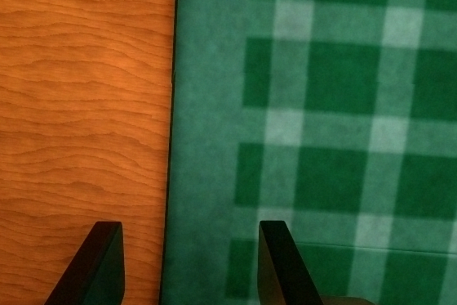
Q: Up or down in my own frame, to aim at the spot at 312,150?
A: up
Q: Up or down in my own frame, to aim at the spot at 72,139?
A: up
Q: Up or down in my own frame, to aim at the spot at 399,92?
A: up
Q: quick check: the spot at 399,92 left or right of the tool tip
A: right
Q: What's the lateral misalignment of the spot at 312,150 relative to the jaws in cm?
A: right by 4.6 centimeters
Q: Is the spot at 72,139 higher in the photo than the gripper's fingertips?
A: yes
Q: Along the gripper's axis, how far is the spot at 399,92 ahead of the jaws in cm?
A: around 4.5 centimeters
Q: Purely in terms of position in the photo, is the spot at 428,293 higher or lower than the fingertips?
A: lower
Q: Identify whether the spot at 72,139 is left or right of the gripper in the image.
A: left
